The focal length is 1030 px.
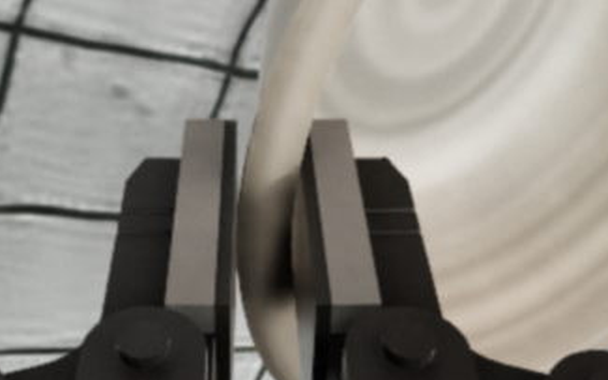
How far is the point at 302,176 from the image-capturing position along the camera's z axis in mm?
122

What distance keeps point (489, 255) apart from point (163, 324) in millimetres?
114

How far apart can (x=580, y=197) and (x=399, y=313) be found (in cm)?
11.6

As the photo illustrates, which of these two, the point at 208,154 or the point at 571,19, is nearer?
the point at 208,154

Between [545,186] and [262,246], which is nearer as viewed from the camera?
[262,246]

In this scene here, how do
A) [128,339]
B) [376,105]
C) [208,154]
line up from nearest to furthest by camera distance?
[128,339] → [208,154] → [376,105]

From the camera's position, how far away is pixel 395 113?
196 millimetres

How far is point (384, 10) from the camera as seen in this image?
0.18 meters

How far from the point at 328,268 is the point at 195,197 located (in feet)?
0.06

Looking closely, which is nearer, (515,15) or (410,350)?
(410,350)

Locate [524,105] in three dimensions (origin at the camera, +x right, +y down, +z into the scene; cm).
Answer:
(4.4, -1.7, 21.1)

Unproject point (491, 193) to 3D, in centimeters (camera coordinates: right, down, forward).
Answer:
(3.7, 0.1, 20.8)

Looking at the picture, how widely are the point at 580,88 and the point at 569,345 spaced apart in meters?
0.05

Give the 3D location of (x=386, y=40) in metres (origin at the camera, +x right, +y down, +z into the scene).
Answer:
(0.014, -0.026, 0.183)

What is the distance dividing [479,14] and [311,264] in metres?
0.10

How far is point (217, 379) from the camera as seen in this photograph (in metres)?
0.11

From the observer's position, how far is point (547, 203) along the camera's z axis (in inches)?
8.22

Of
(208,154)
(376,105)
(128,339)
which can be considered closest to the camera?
(128,339)

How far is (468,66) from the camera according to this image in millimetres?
201

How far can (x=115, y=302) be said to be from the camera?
10.9cm

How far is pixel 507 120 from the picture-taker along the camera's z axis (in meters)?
0.21

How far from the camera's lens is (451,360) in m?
0.10
